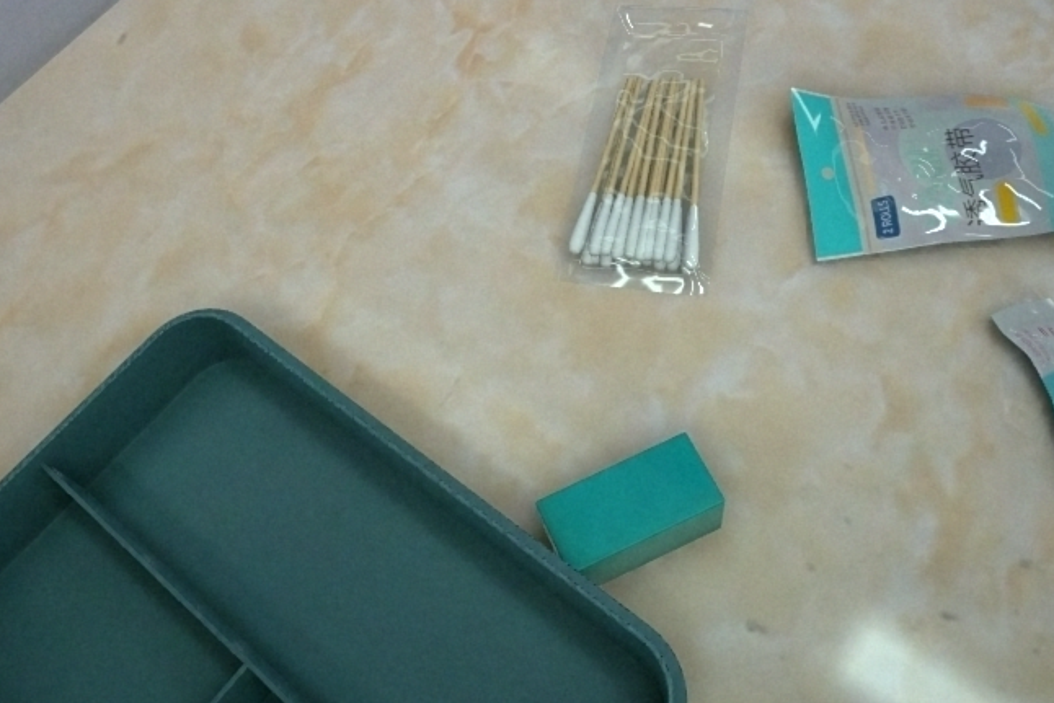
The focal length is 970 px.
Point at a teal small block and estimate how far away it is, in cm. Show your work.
Location: (632, 503)
Edges: (554, 549), (711, 476)
Size in pixels = √((711 - 554)² + (549 - 476)²) = 173 px
Actual size ≈ 5.2 cm
Depth = focal length · actual size / size in pixels = 970 · 5.2 / 173 = 29.2 cm
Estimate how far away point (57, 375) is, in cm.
37.1
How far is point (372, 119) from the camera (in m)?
0.412
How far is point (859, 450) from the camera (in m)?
0.315
